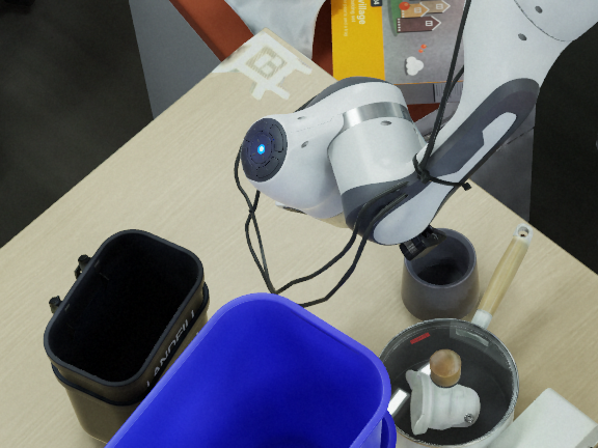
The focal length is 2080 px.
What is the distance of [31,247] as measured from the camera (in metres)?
2.638

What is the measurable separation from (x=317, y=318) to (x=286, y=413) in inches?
9.72

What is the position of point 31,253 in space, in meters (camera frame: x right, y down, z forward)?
(-0.337, 0.037, 2.633)

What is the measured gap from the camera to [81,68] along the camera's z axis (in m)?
3.722

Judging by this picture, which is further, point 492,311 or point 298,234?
point 298,234

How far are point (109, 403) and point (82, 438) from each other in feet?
0.595

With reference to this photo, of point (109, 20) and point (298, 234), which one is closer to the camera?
point (298, 234)

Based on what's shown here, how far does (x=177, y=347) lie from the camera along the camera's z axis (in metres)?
2.354

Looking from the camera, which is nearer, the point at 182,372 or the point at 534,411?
the point at 182,372

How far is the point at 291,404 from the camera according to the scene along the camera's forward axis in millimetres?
2239

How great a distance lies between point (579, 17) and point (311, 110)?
322 mm

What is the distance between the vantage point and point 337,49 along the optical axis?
2947 millimetres

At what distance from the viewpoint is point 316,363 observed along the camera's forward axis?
2115 mm

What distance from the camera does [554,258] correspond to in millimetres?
2580

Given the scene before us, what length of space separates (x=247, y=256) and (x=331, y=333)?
590 millimetres

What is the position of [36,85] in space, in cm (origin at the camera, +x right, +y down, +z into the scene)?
(-46.6, -24.6, 370.9)

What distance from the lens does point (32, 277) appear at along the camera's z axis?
8.576ft
